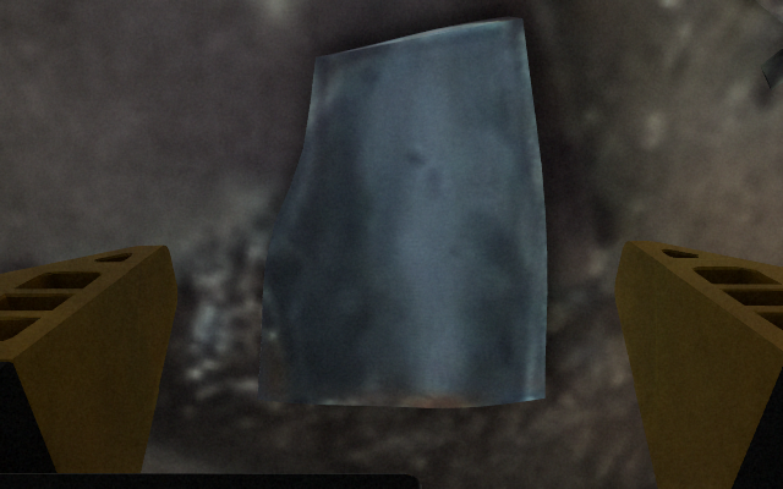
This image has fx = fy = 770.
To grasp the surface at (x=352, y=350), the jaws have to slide left.
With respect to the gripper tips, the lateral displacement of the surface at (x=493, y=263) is 2.3 centimeters to the right.
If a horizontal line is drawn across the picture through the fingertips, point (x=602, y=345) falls below it.
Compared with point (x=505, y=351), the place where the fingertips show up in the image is higher.
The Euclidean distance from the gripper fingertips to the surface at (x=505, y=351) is 5.2 centimeters.
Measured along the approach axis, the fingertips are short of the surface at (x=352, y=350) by 2.0 centimeters.
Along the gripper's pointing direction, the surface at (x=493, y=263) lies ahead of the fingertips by 1.9 centimeters.
